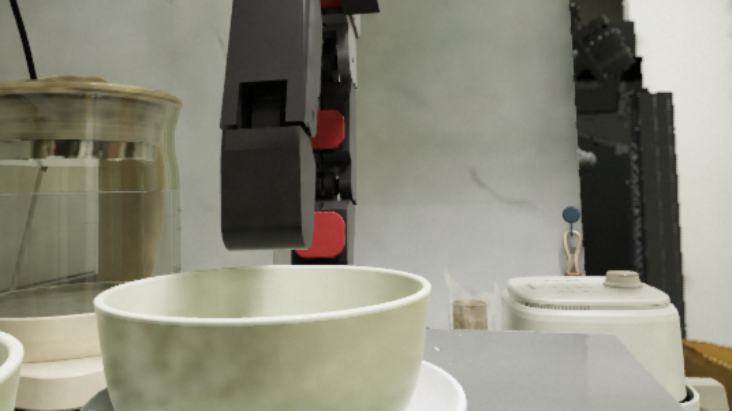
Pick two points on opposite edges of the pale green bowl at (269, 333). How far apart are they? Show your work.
Actual size ≈ 12.3 cm
Edge pixels: (105, 379), (421, 362)
Size in the image = √((421 − 105)² + (379 − 362)²) = 316 px
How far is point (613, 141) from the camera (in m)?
1.03
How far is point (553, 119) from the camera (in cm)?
105.8
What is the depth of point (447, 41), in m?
1.10
